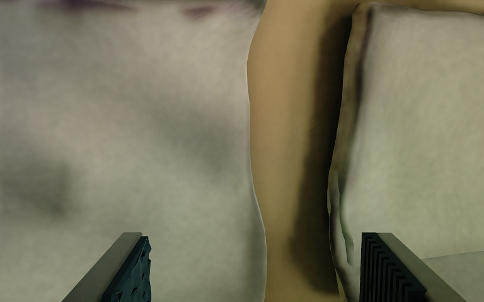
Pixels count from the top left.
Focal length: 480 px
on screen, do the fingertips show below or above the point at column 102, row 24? below
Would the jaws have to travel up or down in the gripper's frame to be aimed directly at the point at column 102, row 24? up
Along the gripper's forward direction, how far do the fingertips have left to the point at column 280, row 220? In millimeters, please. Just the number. 66
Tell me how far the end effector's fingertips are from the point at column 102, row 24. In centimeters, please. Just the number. 9.1
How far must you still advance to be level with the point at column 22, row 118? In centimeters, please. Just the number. 1.8
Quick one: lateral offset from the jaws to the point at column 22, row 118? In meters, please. 0.075 to the left
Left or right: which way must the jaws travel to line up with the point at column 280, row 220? right
